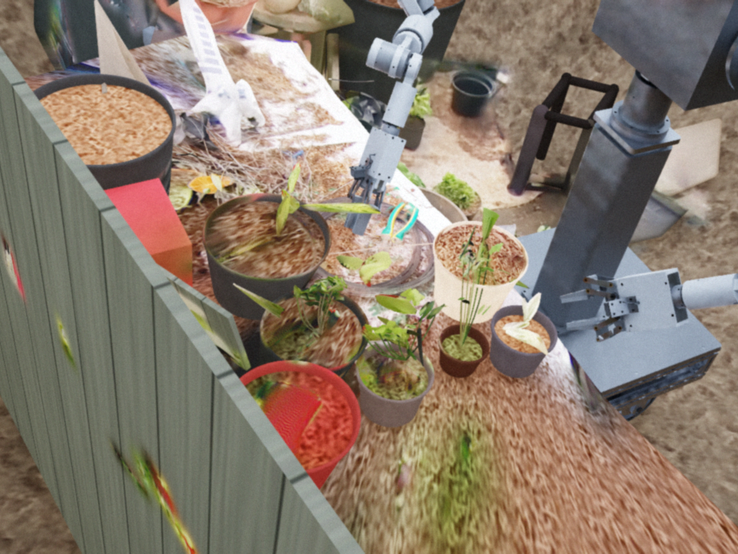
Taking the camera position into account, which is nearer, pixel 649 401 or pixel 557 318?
pixel 557 318

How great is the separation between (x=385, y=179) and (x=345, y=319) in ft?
1.141

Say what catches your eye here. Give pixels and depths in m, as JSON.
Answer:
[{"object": "grey plant pot", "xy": [384, 381], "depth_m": 1.620}, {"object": "herb pot", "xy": [458, 354], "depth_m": 1.729}]

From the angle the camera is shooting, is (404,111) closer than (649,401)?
Yes

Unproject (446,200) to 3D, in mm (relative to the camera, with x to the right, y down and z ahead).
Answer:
(251, -247, 2961)

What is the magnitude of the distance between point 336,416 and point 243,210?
0.503m

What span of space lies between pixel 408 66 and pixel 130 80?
1.858 ft

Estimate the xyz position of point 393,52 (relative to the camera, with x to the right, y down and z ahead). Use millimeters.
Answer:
(49, -451, 1839)

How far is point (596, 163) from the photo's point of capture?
2131 millimetres

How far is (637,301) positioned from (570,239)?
2.694 ft

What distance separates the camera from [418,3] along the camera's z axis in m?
2.060

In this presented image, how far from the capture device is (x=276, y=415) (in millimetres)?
1499

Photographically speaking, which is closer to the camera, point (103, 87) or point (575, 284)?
point (103, 87)

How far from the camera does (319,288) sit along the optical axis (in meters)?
1.549

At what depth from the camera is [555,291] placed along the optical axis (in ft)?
7.860

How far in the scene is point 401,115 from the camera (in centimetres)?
186.4

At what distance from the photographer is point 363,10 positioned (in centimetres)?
342.7

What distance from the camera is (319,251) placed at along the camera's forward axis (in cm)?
175.8
